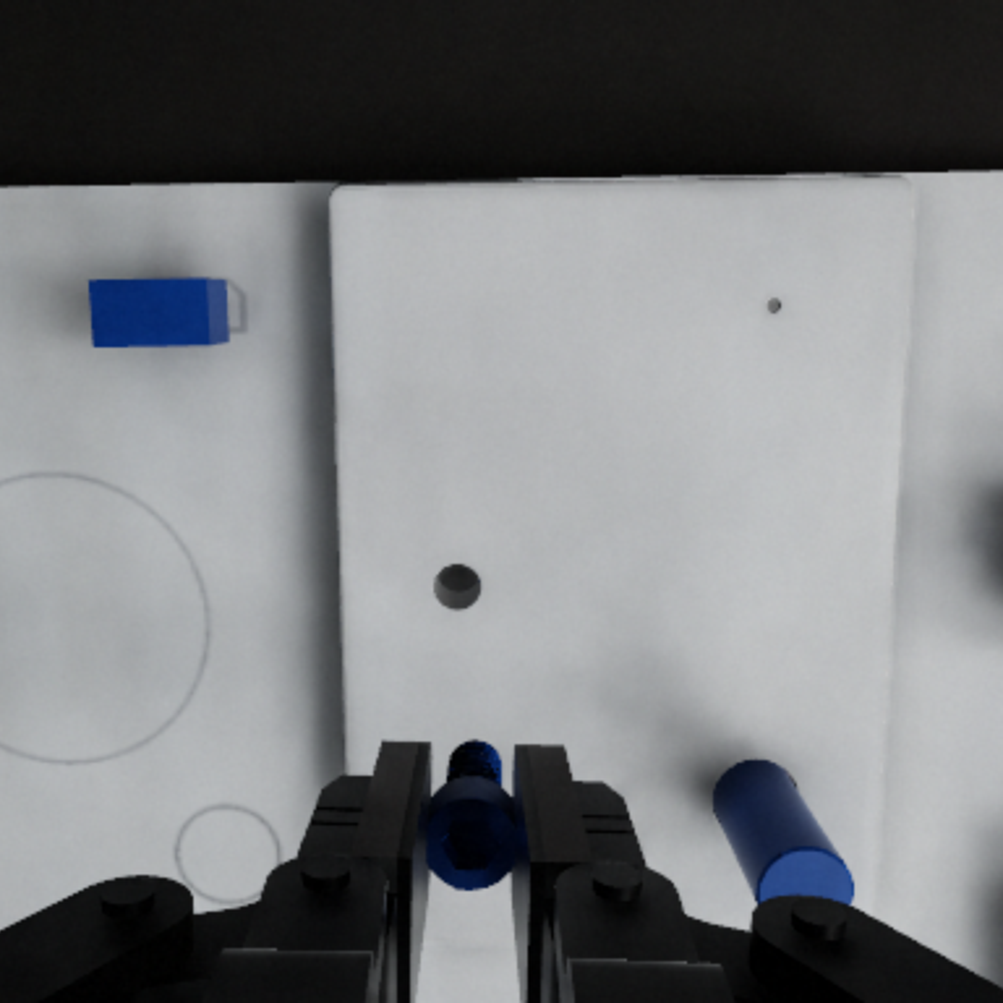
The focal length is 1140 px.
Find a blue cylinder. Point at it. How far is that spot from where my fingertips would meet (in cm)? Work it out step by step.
Where the fingertips would meet: at (470, 832), depth ~ 15.1 cm
Blue cylinder: at (795, 860), depth ~ 19.0 cm
Forward = object depth - fingertip depth = 19.0 - 15.1 = 3.9 cm
Right of the fingertips ~ 5.5 cm
Down from the fingertips ~ 1.6 cm
Straight-line distance = sqrt(forward**2 + right**2 + down**2) = sqrt(3.9**2 + 5.5**2 + 1.6**2) = 6.9 cm
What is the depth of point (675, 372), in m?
0.212
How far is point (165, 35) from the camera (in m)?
0.224
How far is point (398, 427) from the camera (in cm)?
21.5
